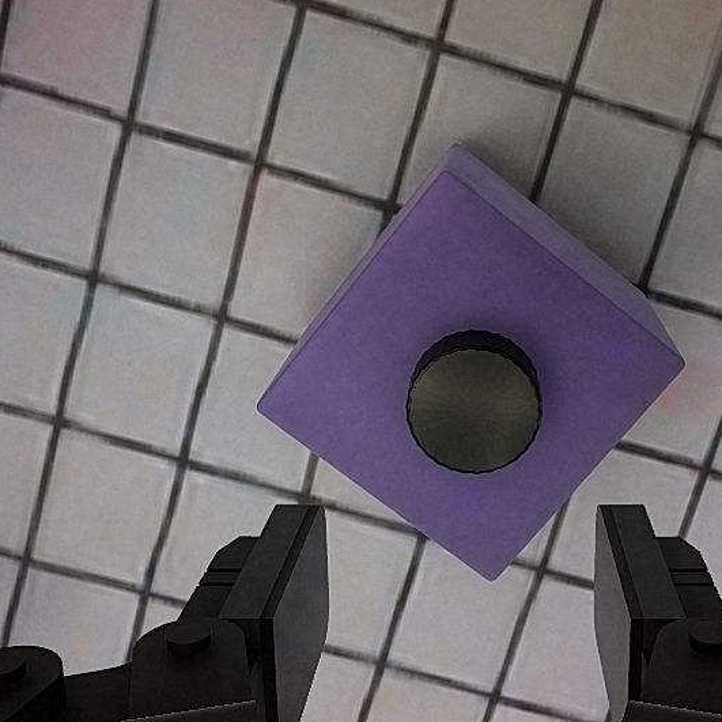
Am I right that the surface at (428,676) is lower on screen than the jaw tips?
yes
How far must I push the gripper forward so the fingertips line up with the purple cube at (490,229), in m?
approximately 0.091 metres
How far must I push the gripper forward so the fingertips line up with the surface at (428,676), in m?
approximately 0.163 metres
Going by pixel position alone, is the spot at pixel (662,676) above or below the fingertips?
below
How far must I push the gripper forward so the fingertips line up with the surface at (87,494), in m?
approximately 0.163 metres
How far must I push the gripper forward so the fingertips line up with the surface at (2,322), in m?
approximately 0.163 metres
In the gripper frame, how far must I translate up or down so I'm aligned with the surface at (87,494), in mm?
55 millimetres down
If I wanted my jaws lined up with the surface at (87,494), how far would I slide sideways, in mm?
119 millimetres left
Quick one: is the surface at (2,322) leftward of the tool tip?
yes
